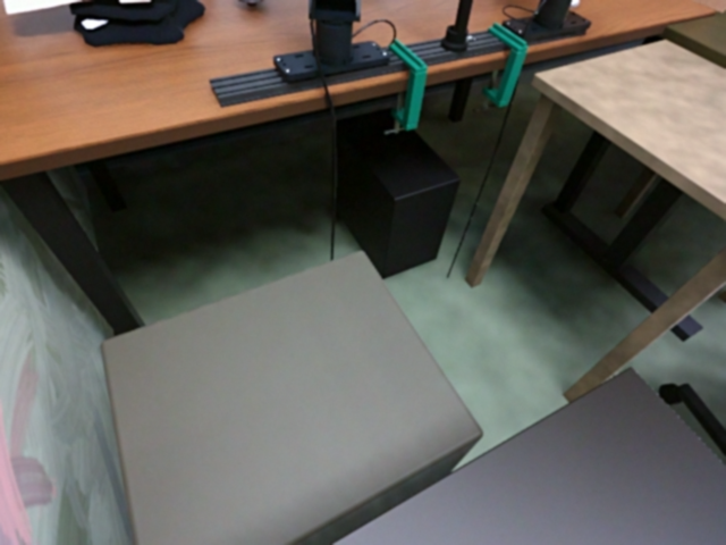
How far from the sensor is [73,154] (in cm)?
60.9

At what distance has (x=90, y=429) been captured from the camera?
81.6cm

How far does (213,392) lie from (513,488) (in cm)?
44.8

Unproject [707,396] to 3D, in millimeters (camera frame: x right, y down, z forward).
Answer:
(995, 359, 1233)

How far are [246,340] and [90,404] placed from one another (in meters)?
0.427

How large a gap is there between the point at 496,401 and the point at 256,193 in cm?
111.8

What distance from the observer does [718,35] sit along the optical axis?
1012 millimetres

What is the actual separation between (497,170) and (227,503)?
1.644 meters

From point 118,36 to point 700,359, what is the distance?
1720mm

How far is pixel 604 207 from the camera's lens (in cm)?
171.7

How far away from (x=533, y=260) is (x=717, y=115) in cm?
73.8

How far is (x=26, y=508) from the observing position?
1.747ft

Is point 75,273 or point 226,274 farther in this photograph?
point 226,274

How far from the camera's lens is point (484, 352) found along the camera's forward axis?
1.277 metres

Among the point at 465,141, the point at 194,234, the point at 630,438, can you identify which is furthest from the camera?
the point at 465,141

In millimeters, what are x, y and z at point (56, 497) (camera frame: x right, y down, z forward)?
(-438, 321, 609)

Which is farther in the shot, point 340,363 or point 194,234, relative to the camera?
point 194,234

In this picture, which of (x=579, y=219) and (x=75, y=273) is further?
(x=579, y=219)

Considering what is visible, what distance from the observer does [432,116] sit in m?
2.048

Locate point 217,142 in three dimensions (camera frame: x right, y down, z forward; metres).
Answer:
(-0.589, -0.525, 1.723)

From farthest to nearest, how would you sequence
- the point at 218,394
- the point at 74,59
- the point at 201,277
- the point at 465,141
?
1. the point at 465,141
2. the point at 201,277
3. the point at 74,59
4. the point at 218,394

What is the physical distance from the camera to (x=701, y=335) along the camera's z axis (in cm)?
136.3

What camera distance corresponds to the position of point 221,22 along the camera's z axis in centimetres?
87.1
